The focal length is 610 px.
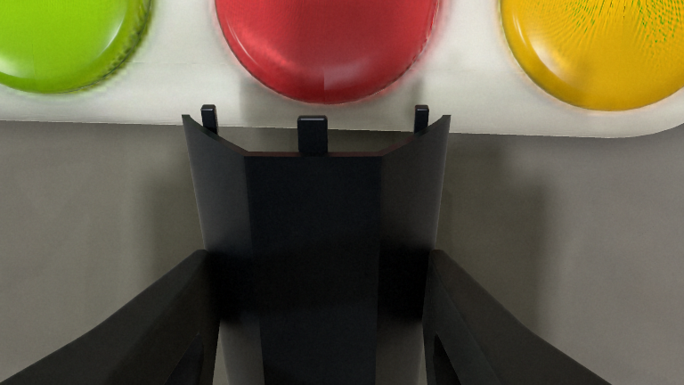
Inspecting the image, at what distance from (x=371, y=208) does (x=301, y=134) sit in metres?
0.015

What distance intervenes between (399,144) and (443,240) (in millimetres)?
87

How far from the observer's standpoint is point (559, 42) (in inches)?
5.00

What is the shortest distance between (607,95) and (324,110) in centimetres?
6.1

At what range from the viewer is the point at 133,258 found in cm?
16.9

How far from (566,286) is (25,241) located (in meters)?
0.149

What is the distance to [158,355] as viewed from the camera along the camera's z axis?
0.252ft

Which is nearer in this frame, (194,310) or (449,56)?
(194,310)

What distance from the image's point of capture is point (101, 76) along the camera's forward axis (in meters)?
0.134

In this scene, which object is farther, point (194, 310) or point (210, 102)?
point (210, 102)

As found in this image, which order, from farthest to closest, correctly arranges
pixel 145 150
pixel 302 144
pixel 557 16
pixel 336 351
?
pixel 145 150 > pixel 557 16 > pixel 336 351 > pixel 302 144

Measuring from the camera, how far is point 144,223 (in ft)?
0.551

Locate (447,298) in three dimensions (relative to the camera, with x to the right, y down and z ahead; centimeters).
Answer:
(1.5, 1.5, 8.6)

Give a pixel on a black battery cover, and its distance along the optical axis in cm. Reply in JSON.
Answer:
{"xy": [345, 306], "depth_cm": 9.6}

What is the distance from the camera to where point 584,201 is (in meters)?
0.163

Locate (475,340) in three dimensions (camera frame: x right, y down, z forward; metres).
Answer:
(0.016, 0.017, 0.072)

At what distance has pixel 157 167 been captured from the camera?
16.6cm

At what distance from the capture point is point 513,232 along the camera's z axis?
16.5 cm
